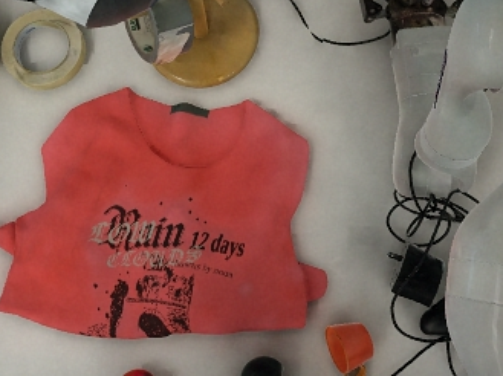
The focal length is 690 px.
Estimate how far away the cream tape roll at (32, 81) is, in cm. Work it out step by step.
Physical span ~ 12.0 cm
Edges: (15, 20), (72, 77)
Span in the image = sqrt((72 - 15)**2 + (77 - 20)**2) = 81 px
Depth = focal length * physical span / span in the image = 690 * 12.0 / 81 = 102.2 cm
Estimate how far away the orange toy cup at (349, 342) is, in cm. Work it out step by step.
Physical span ~ 5.5 cm
Edges: (349, 324), (349, 371)
Span in the image = 371 - 324 = 47 px
Depth = focal length * physical span / span in the image = 690 * 5.5 / 47 = 80.7 cm
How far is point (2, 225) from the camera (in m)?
0.931
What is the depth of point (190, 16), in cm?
84.6
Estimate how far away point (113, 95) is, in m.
0.960
